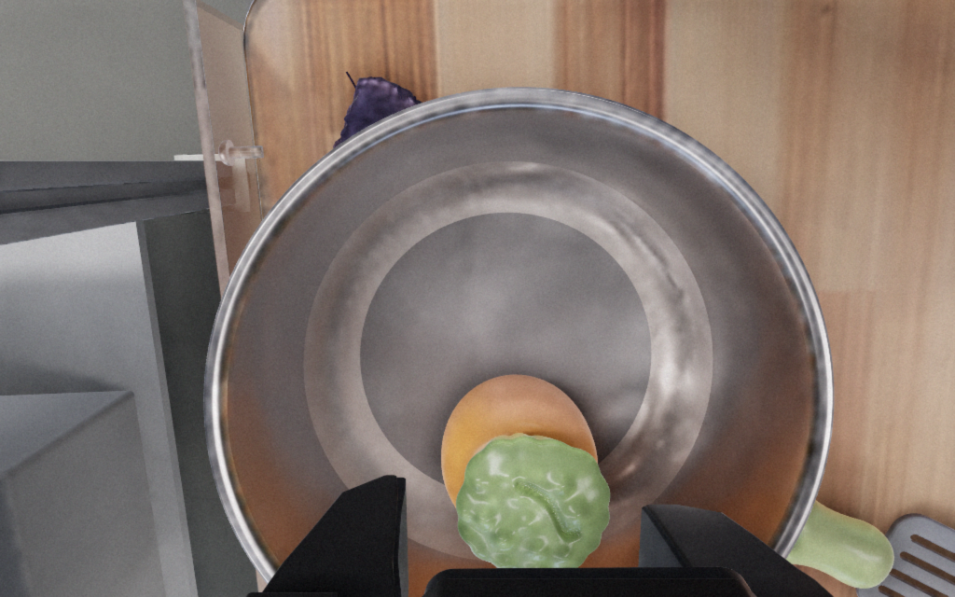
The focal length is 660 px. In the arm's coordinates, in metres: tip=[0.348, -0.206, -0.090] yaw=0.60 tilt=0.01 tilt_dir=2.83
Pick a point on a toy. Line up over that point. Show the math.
Toy: at (536, 498)
Spot straight below the gripper: (521, 525)
Gap right in the picture ≈ 0.003 m
Gap up in the picture ≈ 0.006 m
Picture right, in the arm's axes = (cos(yaw), sin(yaw)) = (cos(0.60), sin(0.60)) = (0.825, 0.565)
Picture up, in the arm's axes = (-sin(yaw), cos(yaw)) = (-0.565, 0.825)
Move = gap right * picture right + gap up * picture up = 0.003 * (0.825, 0.565) + 0.006 * (-0.565, 0.825) = (-0.001, 0.007) m
Goal = tip + move = (0.348, -0.206) + (-0.001, 0.007) = (0.347, -0.199) m
Distance to move = sqrt((-0.001)^2 + 0.007^2) = 0.007 m
Lined up before the move (within 0.02 m)? 0.007 < 0.02, so yes
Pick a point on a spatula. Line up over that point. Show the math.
Spatula: at (863, 548)
Spot straight below the gripper: (521, 525)
Gap right in the picture ≈ 0.096 m
Gap up in the picture ≈ -0.034 m
Picture right, in the arm's axes = (cos(yaw), sin(yaw)) = (cos(0.60), sin(0.60)) = (0.825, 0.565)
Picture up, in the arm's axes = (-sin(yaw), cos(yaw)) = (-0.565, 0.825)
Move = gap right * picture right + gap up * picture up = 0.096 * (0.825, 0.565) + (-0.034) * (-0.565, 0.825) = (0.098, 0.026) m
Goal = tip + move = (0.348, -0.206) + (0.098, 0.026) = (0.446, -0.180) m
Distance to move = sqrt(0.098^2 + 0.026^2) = 0.101 m
Lined up before the move (within 0.02 m)? 0.101 >= 0.02, so no
